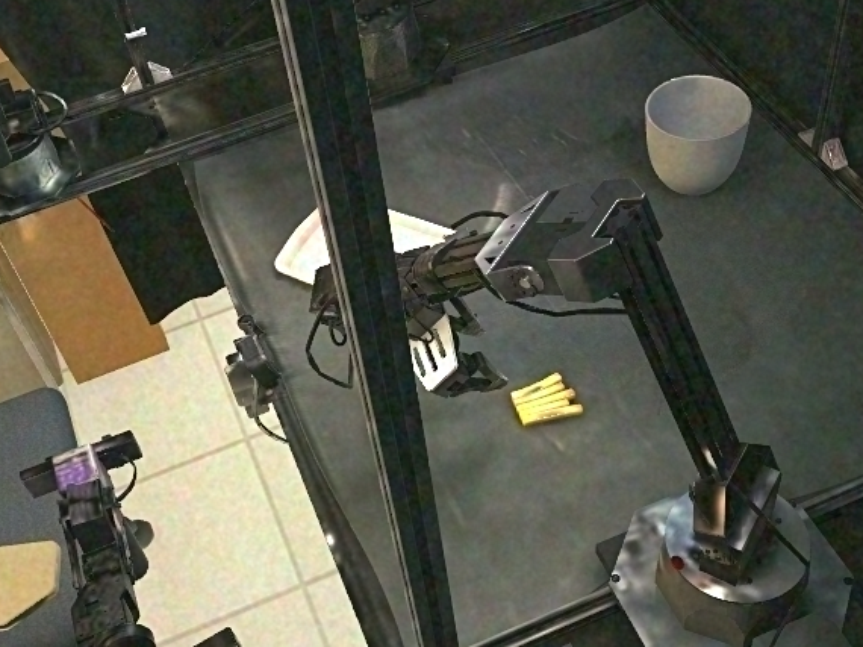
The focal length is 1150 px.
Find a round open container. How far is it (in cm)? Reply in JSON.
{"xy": [709, 132], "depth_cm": 147.0}
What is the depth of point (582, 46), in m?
1.671
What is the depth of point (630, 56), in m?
1.643
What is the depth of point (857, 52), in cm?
138.9
